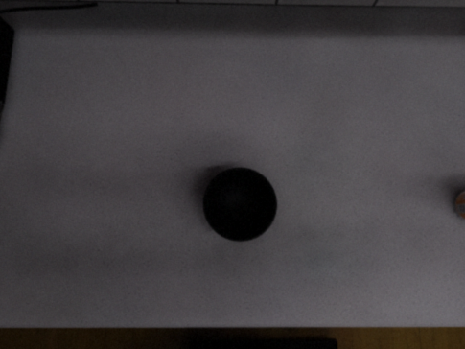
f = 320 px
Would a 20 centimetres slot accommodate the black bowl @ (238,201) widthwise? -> yes
